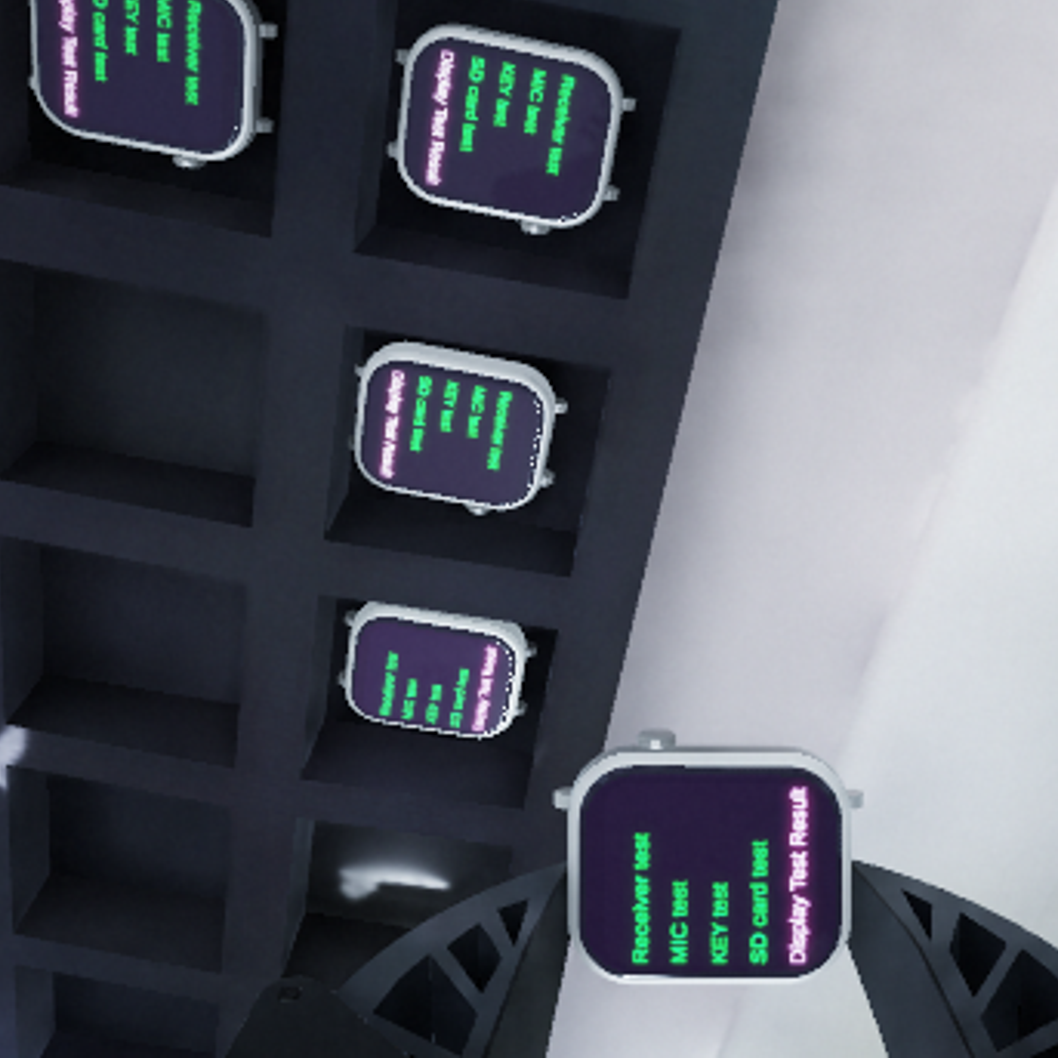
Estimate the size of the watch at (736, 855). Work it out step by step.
Physical size ≈ 4.4 cm
Edge pixels: (567, 855), (850, 855)
Size in the image = 850 - 567 = 283 px
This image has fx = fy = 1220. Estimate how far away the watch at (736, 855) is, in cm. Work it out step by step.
Depth = focal length * physical size / size in the image = 1220 * 4.4 / 283 = 19.0 cm
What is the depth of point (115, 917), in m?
0.35
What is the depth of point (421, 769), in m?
0.33
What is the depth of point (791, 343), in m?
0.29
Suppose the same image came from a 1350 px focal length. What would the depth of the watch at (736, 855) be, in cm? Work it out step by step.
Depth = focal length * physical size / size in the image = 1350 * 4.4 / 283 = 21.0 cm
